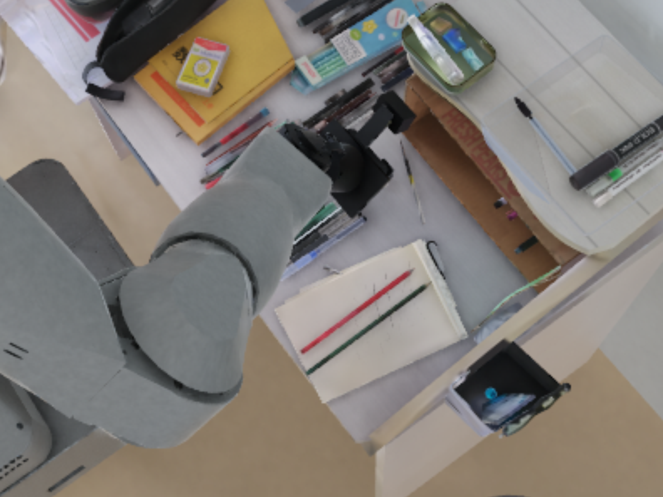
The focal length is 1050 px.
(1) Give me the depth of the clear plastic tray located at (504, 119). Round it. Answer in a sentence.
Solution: The distance between the lens and the clear plastic tray located at (504, 119) is 118cm.
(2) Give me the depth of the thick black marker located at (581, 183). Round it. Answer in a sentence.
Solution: The distance between the lens and the thick black marker located at (581, 183) is 113cm.
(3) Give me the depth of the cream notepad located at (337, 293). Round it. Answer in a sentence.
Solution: The distance between the lens and the cream notepad located at (337, 293) is 128cm.
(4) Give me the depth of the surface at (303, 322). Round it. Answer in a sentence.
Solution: The distance between the lens and the surface at (303, 322) is 127cm.
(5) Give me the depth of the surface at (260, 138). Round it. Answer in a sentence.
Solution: The distance between the lens and the surface at (260, 138) is 100cm.
